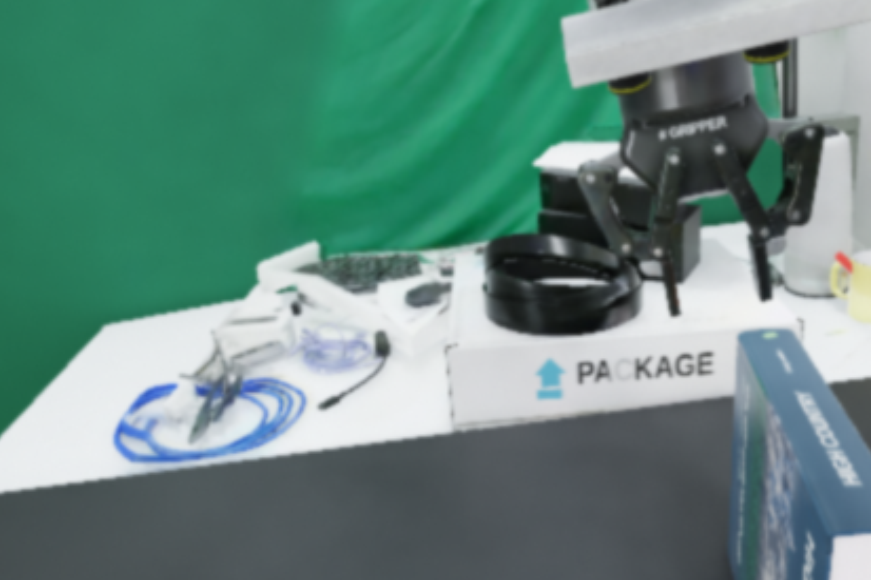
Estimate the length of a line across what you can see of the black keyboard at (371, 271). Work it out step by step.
True span: about 16.7 cm
Edge pixels: (327, 278), (419, 265)
Span in the image = sqrt((419 - 327)^2 + (278 - 265)^2) = 93 px
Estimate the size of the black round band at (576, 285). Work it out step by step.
True span: about 19.9 cm
Edge pixels: (483, 285), (643, 285)
Span in the image = 643 - 483 = 160 px
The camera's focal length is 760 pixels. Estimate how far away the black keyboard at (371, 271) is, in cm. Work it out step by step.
Distance = focal length * true span / span in the image = 760 * 16.7 / 93 = 136.5 cm
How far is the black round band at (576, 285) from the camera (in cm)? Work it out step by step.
Distance = focal length * true span / span in the image = 760 * 19.9 / 160 = 94.5 cm
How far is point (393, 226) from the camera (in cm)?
144.5
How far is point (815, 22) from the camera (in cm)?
32.1
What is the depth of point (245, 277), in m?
1.419
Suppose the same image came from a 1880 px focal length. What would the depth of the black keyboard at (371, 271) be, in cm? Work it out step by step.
Distance = focal length * true span / span in the image = 1880 * 16.7 / 93 = 337.6 cm
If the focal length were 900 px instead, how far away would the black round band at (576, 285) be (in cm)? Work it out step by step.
Distance = focal length * true span / span in the image = 900 * 19.9 / 160 = 111.9 cm
